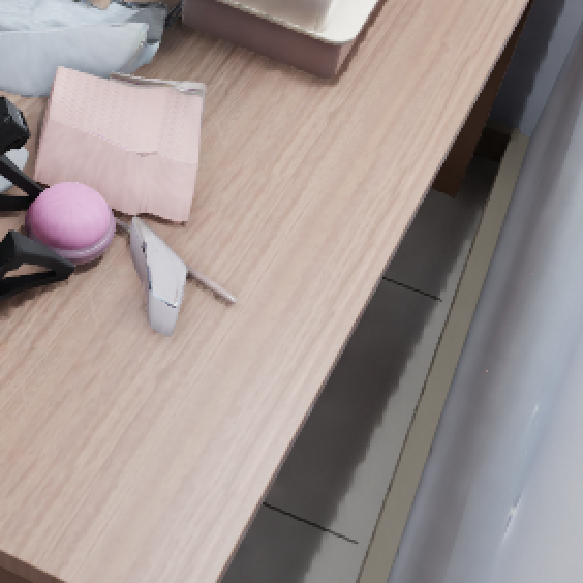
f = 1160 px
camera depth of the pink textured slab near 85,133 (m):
0.91
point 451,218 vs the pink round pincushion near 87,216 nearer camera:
pink round pincushion near 87,216
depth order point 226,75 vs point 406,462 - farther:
point 406,462
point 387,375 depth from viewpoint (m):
1.76
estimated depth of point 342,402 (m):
1.72
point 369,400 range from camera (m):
1.73
